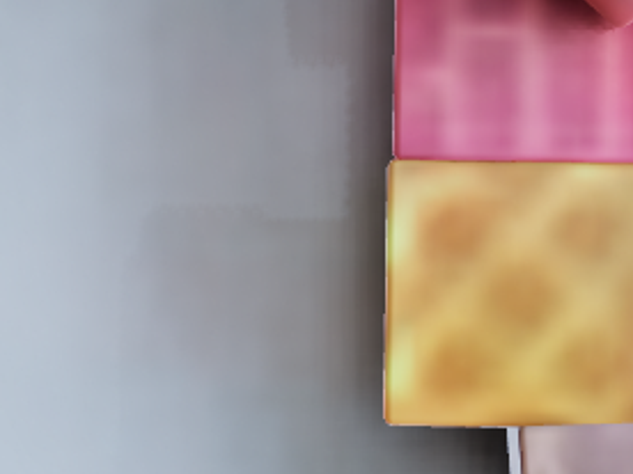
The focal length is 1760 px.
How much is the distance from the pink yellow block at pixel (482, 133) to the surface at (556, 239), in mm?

10

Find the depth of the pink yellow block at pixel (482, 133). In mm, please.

131

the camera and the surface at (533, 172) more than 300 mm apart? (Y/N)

N

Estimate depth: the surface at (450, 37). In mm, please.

131

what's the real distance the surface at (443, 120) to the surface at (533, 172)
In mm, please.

8

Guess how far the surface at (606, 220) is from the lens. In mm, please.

130

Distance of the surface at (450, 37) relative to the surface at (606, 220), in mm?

18

